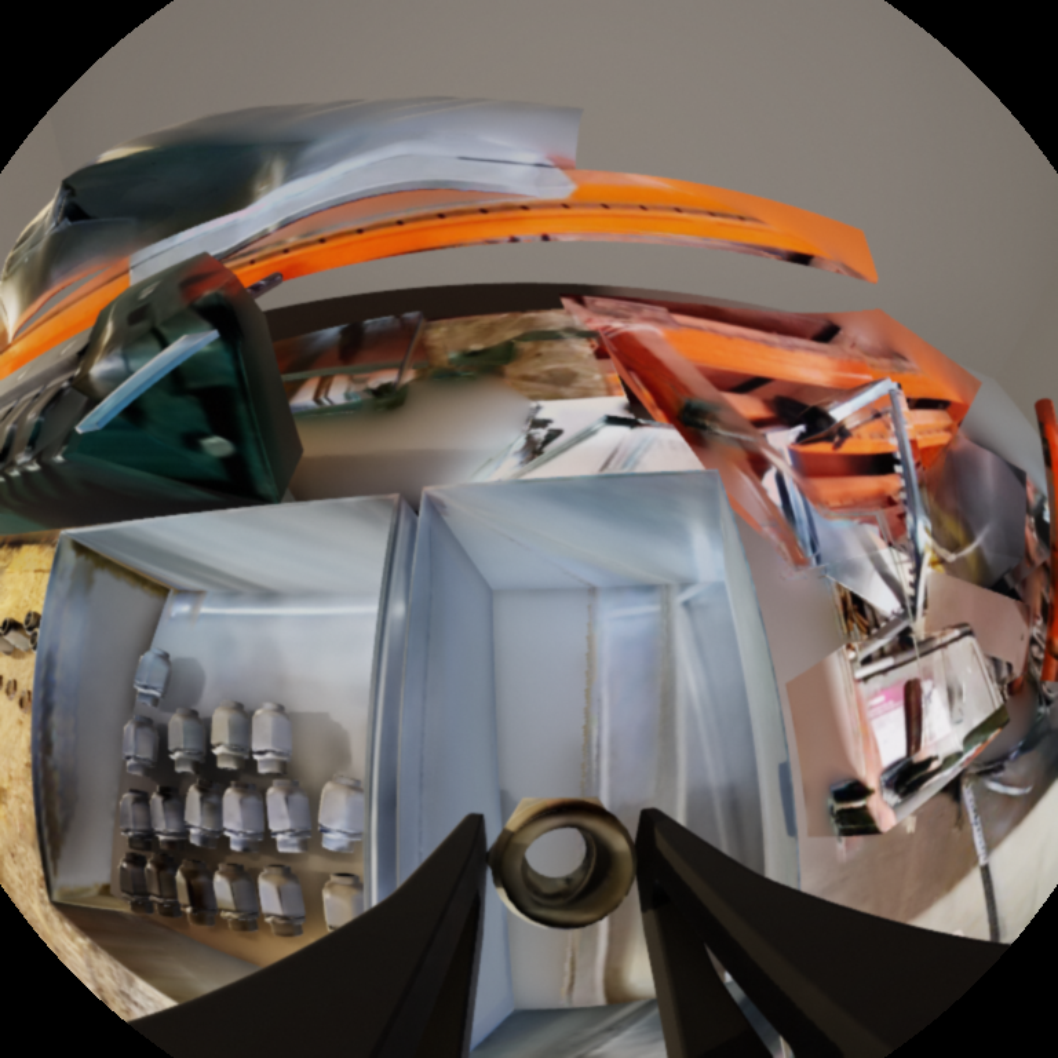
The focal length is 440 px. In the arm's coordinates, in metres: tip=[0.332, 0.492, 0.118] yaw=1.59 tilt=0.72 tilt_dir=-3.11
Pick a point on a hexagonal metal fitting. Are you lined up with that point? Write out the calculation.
Hexagonal metal fitting: at (200, 893)
Going straight down, the gripper lands at: (542, 813)
Offset right in the picture ~ -0.203 m
Offset up in the picture ~ -0.087 m
Picture right, in the arm's axes = (cos(yaw), sin(yaw)) = (cos(1.59), sin(1.59)) = (-0.019, 1.000)
Picture up, in the arm's axes = (-sin(yaw), cos(yaw)) = (-1.000, -0.019)
Move = offset right * picture right + offset up * picture up = -0.203 * (-0.019, 1.000) + (-0.087) * (-1.000, -0.019) = (0.091, -0.201) m
New position = tip + move = (0.332, 0.492) + (0.091, -0.201) = (0.423, 0.291) m
Length of the move = sqrt(0.091**2 + (-0.201)**2) = 0.221 m
Lined up (within 0.02 m)? 0.221 >= 0.02, so no
